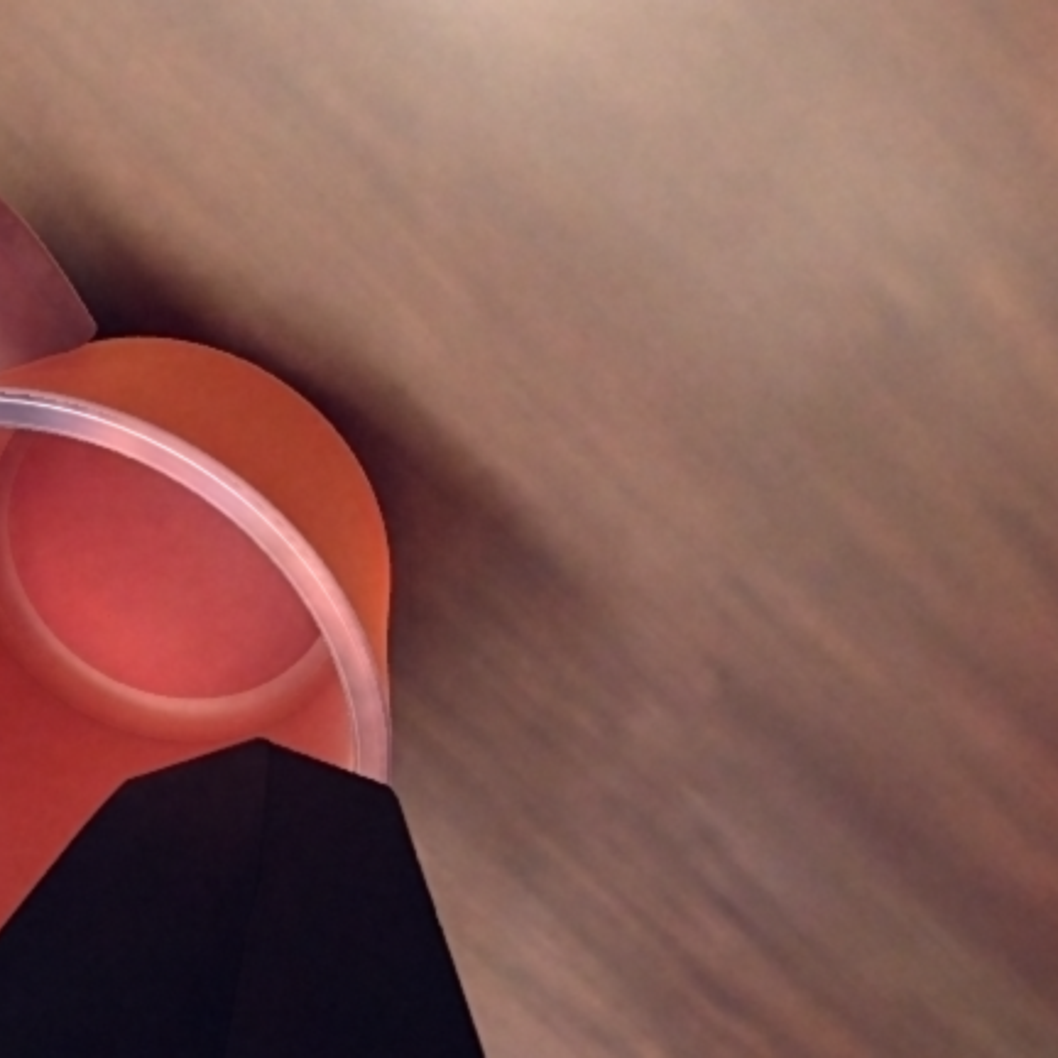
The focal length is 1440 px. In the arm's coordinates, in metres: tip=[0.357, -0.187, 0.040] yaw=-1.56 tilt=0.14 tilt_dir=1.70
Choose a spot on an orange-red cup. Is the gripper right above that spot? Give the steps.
Orange-red cup: at (25, 566)
Spot straight below the gripper: (354, 654)
Gap right in the image ≈ -0.041 m
Gap up in the image ≈ -0.007 m, after correcting for the viewing angle (in raw pixels, the point is above the landing spot)
Image right, in the arm's axes = (cos(yaw), sin(yaw)) = (cos(-1.56), sin(-1.56)) = (0.011, -1.000)
Image up, in the arm's axes = (-sin(yaw), cos(yaw)) = (1.000, 0.011)
Move = gap right · image right + gap up · image up = -0.041 · (0.011, -1.000) + (-0.007) · (1.000, 0.011) = (-0.007, 0.041) m
Goal = tip + move = (0.357, -0.187) + (-0.007, 0.041) = (0.350, -0.146) m
Distance to move = √((-0.007)² + 0.041²) = 0.042 m
Lined up (within 0.02 m)? 0.042 ≥ 0.02, so no
